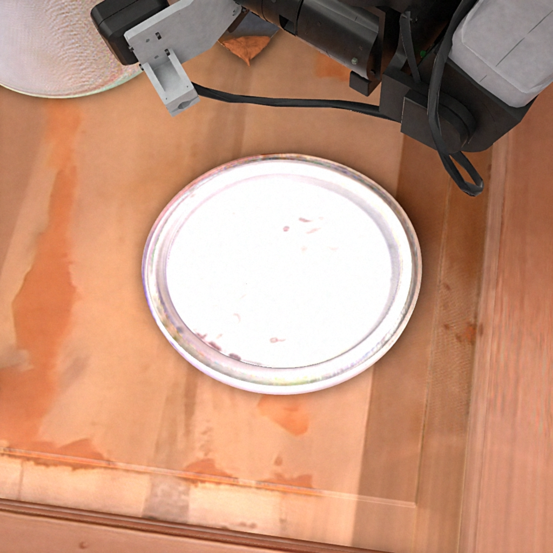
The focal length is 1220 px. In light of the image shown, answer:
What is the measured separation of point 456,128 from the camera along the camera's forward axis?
0.636 metres

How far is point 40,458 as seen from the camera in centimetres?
76.7

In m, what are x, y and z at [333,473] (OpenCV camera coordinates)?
(0.035, 0.121, 0.751)

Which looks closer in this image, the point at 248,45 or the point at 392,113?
the point at 392,113

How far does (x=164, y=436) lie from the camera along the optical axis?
76.8cm

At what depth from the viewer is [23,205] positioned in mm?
858

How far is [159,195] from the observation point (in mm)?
857

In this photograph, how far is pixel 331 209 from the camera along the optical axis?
83.5 centimetres

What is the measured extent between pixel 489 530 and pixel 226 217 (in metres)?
0.273

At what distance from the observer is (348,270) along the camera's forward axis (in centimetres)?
80.9

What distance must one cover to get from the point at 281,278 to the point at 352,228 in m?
0.062

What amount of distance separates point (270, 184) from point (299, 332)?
11.8cm

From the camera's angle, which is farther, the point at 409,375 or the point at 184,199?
the point at 184,199

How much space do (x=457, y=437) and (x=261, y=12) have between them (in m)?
0.289

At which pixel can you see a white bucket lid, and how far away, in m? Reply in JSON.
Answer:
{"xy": [309, 319], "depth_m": 0.792}

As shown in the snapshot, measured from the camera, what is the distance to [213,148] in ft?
2.868

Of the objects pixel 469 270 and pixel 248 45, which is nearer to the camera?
pixel 469 270

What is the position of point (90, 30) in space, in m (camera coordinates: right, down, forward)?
(-0.129, -0.171, 0.847)
